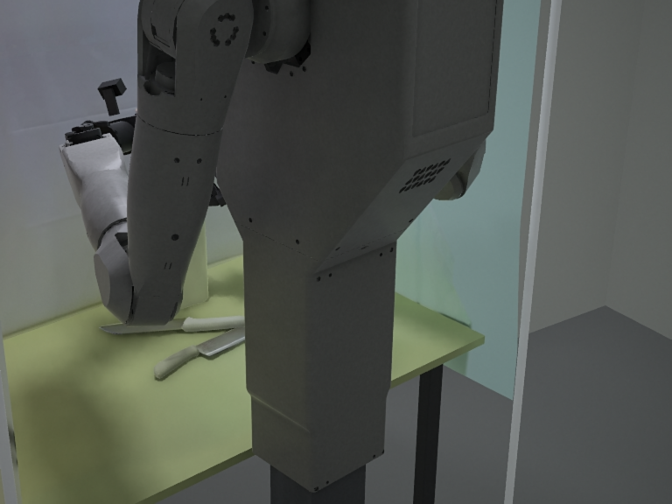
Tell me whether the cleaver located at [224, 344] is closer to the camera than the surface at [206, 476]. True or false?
False
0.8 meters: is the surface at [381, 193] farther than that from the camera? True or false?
True
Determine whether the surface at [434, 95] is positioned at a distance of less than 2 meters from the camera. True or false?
True
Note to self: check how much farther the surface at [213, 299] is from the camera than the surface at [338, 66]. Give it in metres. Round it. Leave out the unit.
1.0
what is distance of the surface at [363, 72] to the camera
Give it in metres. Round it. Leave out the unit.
1.4
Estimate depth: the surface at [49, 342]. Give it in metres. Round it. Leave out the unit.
2.3
